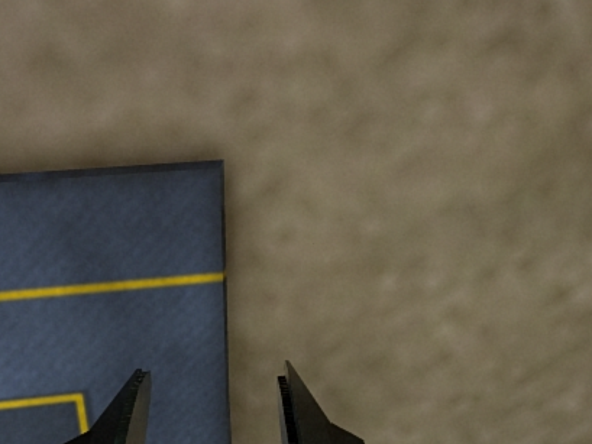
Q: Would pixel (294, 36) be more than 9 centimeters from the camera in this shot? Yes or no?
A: yes
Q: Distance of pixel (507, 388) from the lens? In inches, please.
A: 7.7 inches
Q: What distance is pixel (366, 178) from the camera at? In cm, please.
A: 15.1 centimeters
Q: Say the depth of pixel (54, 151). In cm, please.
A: 12.9 centimeters
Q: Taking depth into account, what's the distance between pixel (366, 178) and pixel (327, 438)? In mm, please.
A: 66 millimeters
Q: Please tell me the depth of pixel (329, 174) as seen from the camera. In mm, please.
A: 148 millimeters
